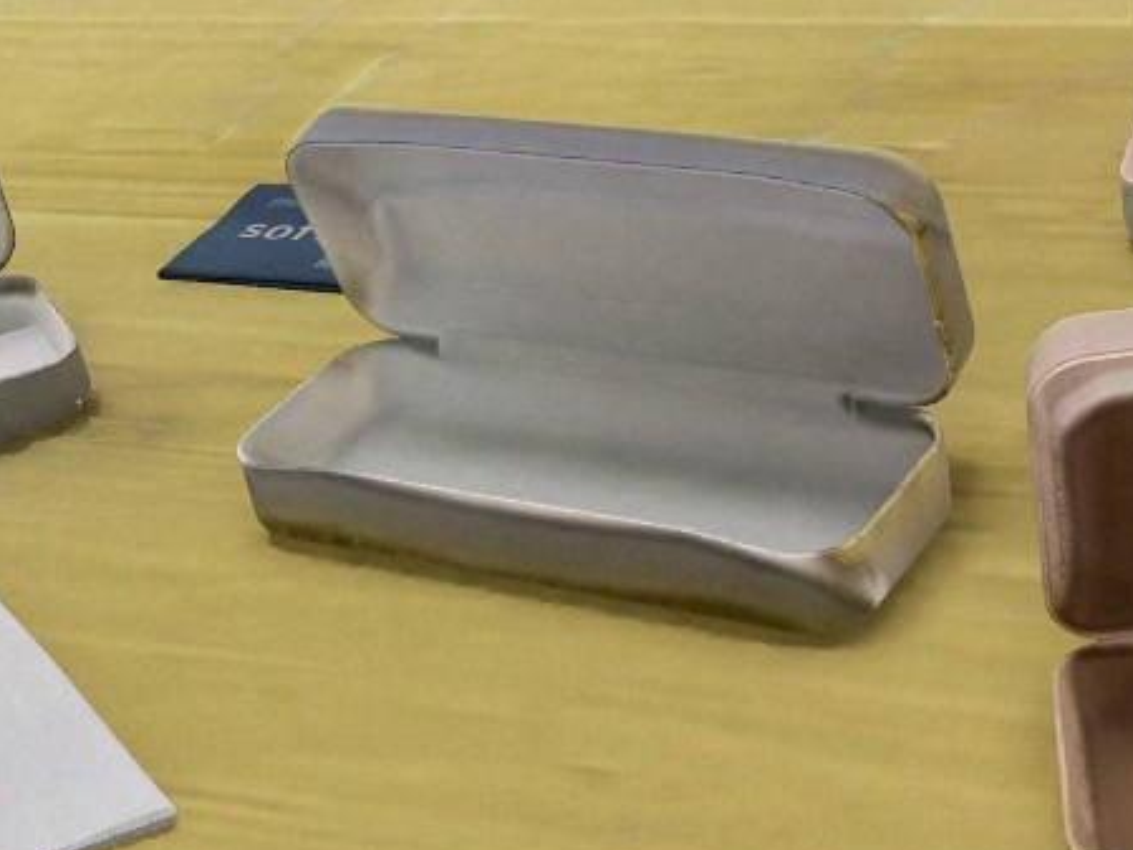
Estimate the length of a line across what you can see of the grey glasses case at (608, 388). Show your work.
Actual size ≈ 9.9 cm
Opposite edges: (574, 592), (652, 129)
Apparent size = √((652 - 574)² + (592 - 129)²) = 470 px
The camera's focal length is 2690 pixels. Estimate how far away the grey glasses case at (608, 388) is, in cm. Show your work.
Depth = focal length · actual size / apparent size = 2690 · 9.9 / 470 = 56.7 cm
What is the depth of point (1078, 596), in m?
0.51
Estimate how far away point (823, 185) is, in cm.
53.7
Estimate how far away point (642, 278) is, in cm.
61.1
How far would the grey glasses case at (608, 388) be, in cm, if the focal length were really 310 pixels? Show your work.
Depth = focal length · actual size / apparent size = 310 · 9.9 / 470 = 6.5 cm
